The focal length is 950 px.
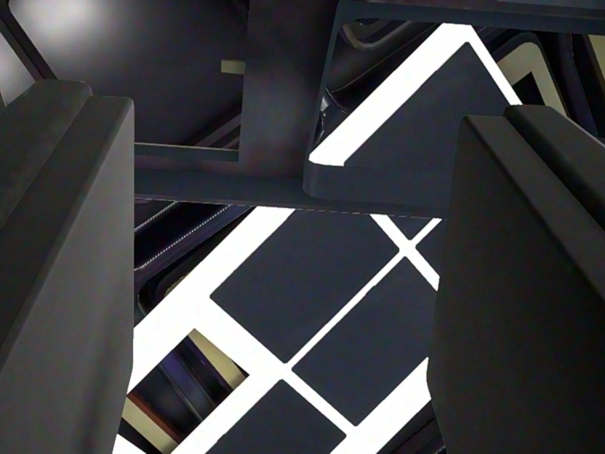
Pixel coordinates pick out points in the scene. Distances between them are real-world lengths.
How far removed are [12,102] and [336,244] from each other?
0.172m

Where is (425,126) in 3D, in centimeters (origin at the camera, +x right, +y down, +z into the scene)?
(2.9, -2.4, 22.7)

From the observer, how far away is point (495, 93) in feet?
0.761

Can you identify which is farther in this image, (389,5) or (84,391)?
(389,5)

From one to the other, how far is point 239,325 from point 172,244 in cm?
2.8

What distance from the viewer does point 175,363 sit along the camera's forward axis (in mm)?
234

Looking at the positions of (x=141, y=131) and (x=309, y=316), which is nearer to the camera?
(x=141, y=131)

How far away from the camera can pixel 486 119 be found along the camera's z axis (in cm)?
6.7

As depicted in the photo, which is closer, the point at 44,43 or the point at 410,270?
the point at 44,43

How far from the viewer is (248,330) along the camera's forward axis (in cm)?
22.9

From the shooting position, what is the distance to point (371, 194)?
0.422 feet

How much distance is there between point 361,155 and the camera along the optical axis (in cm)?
22.3

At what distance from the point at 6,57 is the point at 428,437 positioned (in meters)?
0.161

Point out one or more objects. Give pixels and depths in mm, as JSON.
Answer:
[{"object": "dark grey tile", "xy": [356, 364], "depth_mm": 248}]

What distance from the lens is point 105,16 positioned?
0.654ft

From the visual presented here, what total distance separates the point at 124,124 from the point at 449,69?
0.559ft

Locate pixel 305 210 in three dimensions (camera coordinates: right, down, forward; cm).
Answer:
(0.1, -0.4, 22.2)

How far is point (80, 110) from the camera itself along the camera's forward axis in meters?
0.062
